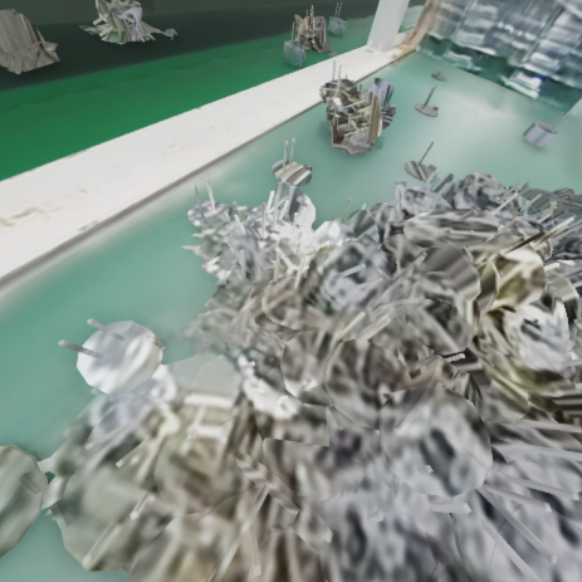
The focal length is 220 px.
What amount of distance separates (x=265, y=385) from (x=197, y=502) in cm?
3.2

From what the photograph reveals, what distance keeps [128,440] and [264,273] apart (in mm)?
62

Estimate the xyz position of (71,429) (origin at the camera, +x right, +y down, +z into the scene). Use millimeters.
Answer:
(-63, 40, 68)

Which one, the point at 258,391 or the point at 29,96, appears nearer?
the point at 258,391

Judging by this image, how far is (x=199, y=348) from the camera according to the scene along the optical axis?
0.083 m

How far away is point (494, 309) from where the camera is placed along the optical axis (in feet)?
0.239

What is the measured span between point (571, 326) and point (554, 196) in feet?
0.378

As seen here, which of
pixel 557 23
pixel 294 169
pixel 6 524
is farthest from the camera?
pixel 557 23

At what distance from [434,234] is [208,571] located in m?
0.100

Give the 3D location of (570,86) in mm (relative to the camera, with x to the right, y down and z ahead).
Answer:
(390, -286, 280)

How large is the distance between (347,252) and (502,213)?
81mm

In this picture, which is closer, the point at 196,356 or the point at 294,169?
the point at 196,356

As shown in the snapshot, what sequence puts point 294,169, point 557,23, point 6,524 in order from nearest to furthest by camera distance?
point 6,524
point 294,169
point 557,23

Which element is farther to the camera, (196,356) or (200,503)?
(196,356)

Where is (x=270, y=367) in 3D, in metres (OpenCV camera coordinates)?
(-0.006, 0.026, 0.077)

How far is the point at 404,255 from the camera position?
0.074m

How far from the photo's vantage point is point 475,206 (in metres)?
0.093

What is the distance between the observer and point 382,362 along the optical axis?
2.47 inches

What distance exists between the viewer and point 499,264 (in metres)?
0.072

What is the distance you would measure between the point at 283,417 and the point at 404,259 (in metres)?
0.062

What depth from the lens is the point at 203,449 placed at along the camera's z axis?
0.065 metres

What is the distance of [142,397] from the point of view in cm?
6.9

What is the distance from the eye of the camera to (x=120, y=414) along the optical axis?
0.219 feet
